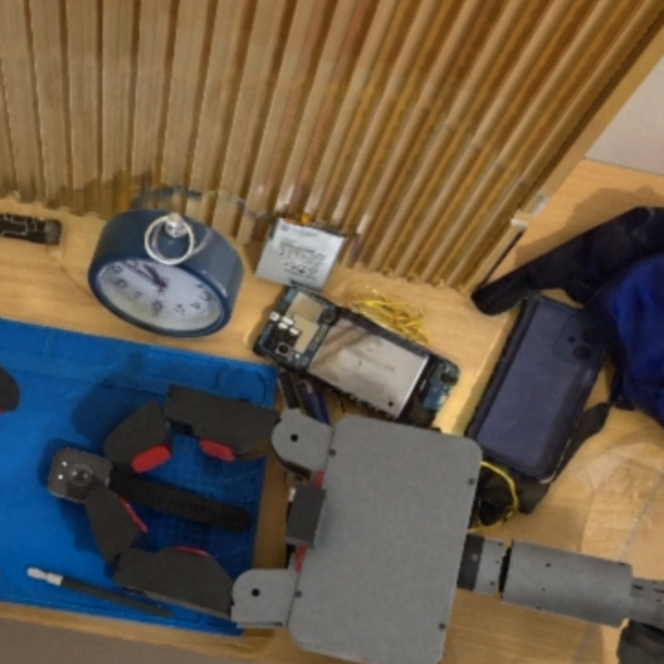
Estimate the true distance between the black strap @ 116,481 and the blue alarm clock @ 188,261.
18.5 cm

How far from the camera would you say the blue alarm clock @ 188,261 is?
93.0 cm

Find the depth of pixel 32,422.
99.0 cm

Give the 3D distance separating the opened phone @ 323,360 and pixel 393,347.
6.3 cm

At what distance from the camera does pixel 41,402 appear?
99.7 cm

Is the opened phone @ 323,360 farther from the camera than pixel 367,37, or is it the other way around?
the opened phone @ 323,360

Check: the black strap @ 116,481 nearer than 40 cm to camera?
no

